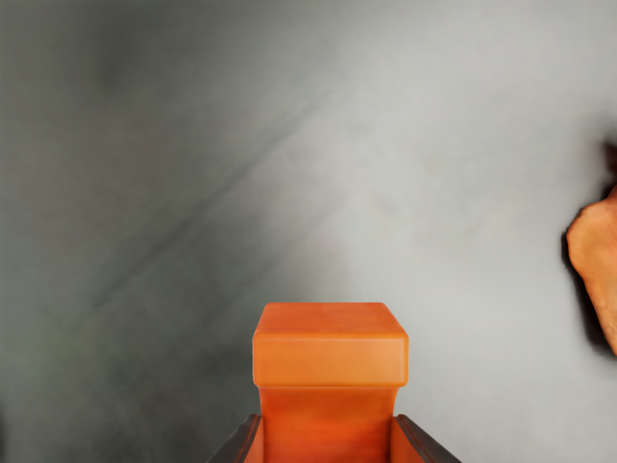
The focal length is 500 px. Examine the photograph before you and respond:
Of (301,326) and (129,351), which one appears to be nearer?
(301,326)

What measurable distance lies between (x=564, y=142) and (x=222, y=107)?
137 millimetres

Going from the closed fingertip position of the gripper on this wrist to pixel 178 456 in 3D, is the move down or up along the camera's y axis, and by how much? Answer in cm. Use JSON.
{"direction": "down", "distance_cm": 4.7}

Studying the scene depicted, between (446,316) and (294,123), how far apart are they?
0.324ft

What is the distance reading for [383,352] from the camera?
0.094 meters

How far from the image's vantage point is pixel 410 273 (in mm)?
202

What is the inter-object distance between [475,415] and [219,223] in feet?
0.426

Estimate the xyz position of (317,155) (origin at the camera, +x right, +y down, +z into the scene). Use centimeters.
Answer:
(0.4, -3.0, 20.0)

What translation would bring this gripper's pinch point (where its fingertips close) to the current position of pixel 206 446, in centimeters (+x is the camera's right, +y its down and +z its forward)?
(-4.5, 4.3, 9.0)

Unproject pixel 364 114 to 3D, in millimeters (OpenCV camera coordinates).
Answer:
(22, -46, 199)

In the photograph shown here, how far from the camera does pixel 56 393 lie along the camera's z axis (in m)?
0.203

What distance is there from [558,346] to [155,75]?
19.5cm

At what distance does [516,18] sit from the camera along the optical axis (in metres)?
0.198

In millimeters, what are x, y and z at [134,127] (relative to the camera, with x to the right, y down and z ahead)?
(-69, -41, 199)

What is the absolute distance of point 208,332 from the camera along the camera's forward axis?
20.2cm

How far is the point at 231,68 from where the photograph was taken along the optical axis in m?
0.199

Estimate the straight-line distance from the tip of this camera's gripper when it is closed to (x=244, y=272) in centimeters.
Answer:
9.6

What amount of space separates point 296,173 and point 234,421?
0.104 meters

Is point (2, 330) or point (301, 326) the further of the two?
point (2, 330)

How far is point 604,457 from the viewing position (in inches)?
8.05

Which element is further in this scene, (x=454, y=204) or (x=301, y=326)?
(x=454, y=204)

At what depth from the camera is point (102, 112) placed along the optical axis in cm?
19.9

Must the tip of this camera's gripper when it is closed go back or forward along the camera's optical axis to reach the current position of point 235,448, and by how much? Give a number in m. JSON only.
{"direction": "back", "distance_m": 0.027}

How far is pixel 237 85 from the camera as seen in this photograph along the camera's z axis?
19.9cm

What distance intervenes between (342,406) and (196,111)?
13.5 cm
